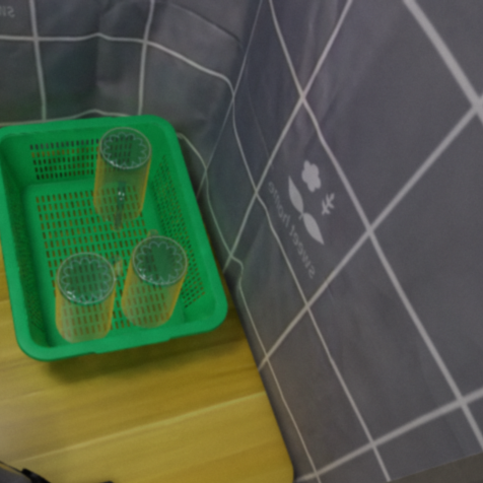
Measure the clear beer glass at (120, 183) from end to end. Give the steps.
Real span ≈ 14.4 cm
Edges: (115, 231), (128, 126)
Span in the image = sqrt((128 - 115)^2 + (231 - 126)^2) = 106 px
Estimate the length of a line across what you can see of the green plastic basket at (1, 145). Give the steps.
Real span ≈ 26.5 cm
Edges: (1, 248), (200, 216)
Span in the image = sqrt((200 - 1)^2 + (248 - 216)^2) = 202 px
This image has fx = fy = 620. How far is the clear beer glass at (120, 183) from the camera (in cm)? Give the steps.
Distance from the camera = focal length * real span / span in the image = 620 * 14.4 / 106 = 84.2 cm
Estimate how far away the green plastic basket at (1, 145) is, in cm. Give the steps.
Distance from the camera = focal length * real span / span in the image = 620 * 26.5 / 202 = 81.3 cm
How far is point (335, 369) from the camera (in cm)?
65.3
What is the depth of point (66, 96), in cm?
89.2
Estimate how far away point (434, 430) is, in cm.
52.1
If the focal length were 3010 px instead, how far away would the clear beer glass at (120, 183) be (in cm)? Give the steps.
Distance from the camera = focal length * real span / span in the image = 3010 * 14.4 / 106 = 408.9 cm
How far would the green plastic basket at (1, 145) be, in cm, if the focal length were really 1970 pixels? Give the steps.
Distance from the camera = focal length * real span / span in the image = 1970 * 26.5 / 202 = 258.4 cm
